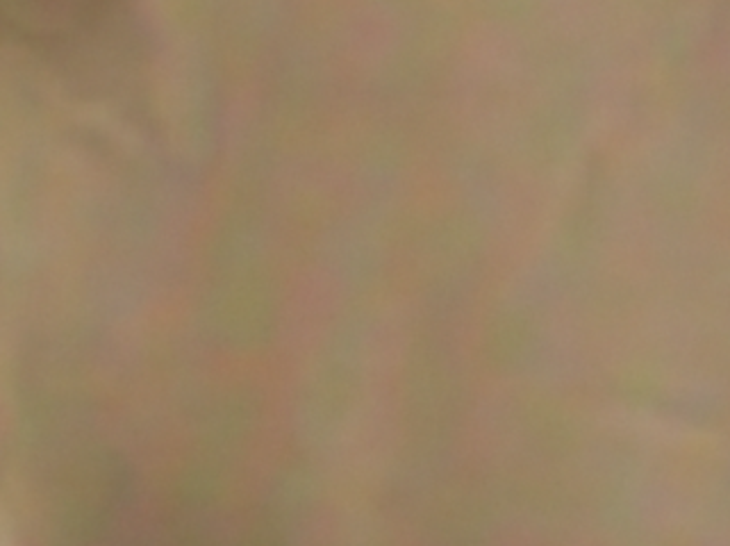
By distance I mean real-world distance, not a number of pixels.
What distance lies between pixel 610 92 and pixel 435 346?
21 millimetres

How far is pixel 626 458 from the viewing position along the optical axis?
117 millimetres

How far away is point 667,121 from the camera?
115mm

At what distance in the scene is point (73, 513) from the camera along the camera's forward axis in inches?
4.59

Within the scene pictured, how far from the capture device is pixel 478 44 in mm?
114

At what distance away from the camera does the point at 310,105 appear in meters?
0.114

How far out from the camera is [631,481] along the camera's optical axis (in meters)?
0.117

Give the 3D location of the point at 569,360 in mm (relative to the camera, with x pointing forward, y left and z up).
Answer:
(116, -14, -6)

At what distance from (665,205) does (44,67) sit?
0.140 feet

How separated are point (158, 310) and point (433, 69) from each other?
0.025m

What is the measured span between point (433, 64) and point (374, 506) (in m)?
0.030

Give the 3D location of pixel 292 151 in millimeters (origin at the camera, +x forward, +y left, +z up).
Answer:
(114, 5, 8)

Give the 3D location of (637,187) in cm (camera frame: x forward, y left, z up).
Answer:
(11.5, -1.8, 0.6)

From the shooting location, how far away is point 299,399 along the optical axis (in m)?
0.116

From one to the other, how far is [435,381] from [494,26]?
0.95 inches

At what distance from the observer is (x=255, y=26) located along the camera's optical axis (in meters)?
0.114

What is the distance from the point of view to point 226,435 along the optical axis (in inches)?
4.58
